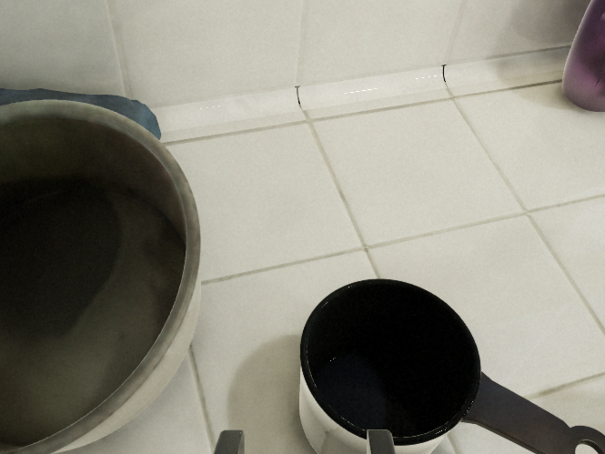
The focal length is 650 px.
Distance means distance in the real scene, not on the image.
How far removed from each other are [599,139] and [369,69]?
171 mm

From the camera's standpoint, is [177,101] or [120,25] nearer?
[120,25]

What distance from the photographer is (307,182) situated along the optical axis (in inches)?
16.27

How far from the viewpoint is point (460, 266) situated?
38.1 centimetres

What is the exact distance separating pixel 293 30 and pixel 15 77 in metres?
0.17

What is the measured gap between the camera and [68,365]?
1.023ft

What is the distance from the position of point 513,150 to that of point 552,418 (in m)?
0.23

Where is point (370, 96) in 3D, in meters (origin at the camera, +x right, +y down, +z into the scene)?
(0.049, -0.094, 0.468)

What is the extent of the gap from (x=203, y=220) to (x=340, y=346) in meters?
0.12

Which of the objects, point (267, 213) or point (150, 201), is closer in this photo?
point (150, 201)

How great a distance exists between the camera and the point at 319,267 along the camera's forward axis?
374 mm

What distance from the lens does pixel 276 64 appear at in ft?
1.42

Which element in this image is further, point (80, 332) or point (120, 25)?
point (120, 25)

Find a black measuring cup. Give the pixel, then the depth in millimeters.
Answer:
(426, 357), 321 millimeters

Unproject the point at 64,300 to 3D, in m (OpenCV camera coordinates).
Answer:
(-0.119, 0.037, 0.327)

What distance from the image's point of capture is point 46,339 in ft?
1.04

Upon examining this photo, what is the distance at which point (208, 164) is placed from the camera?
41.7cm

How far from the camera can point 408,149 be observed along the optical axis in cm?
43.8
